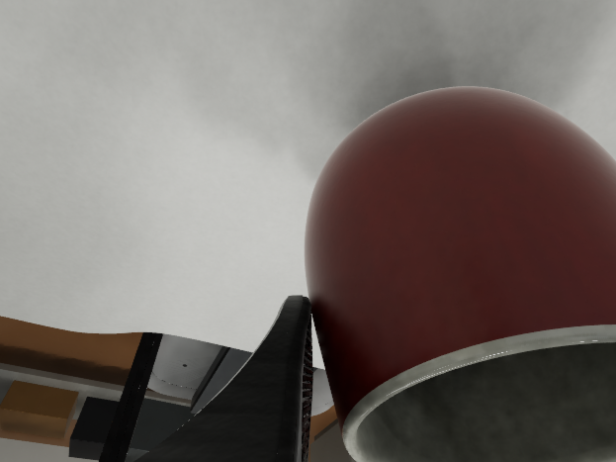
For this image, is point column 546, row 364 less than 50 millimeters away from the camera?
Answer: No
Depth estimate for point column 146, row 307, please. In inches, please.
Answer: 10.0 inches
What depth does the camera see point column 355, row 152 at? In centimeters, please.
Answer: 10.2 centimeters
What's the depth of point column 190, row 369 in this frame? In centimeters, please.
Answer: 91.7 centimeters
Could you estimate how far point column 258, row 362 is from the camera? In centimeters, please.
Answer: 7.5 centimeters
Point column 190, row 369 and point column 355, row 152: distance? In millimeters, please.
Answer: 927 millimeters
